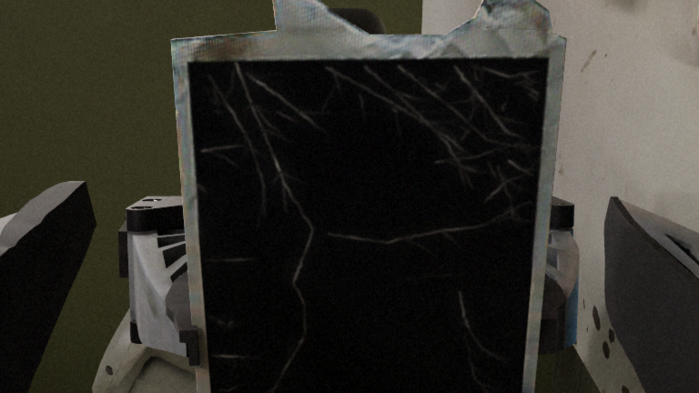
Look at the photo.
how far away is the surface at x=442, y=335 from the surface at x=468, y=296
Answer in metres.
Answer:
0.010 metres
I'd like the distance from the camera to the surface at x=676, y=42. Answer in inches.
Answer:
14.9 inches
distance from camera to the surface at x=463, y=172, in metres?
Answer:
0.140 metres
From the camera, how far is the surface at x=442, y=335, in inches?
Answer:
6.0 inches
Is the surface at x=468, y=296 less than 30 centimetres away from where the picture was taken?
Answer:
yes
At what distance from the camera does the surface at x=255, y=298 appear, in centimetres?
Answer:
14.7 centimetres
